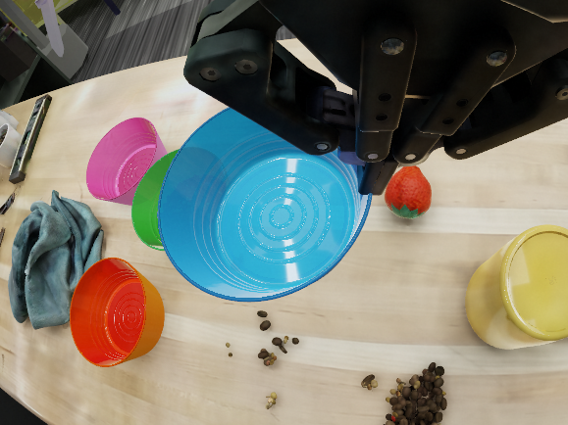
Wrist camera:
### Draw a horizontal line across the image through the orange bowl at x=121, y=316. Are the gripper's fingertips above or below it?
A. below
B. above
B.

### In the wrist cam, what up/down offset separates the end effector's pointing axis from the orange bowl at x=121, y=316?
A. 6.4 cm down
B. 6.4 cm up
A.

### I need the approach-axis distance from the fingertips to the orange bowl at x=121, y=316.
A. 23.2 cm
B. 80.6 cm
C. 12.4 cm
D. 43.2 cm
A.

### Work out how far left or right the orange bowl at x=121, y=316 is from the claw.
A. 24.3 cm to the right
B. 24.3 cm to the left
B.

